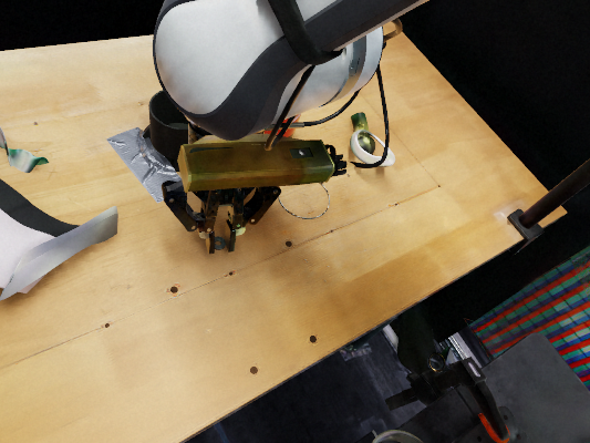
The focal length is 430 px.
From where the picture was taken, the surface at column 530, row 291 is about 1.17 m away.
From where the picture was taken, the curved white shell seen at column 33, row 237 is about 0.45 m away.
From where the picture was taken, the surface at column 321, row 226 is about 0.62 m away.
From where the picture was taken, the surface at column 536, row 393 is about 0.57 m away.
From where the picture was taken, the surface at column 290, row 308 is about 0.54 m away.
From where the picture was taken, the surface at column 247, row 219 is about 0.53 m away.
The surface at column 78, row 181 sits 0.56 m from the camera.
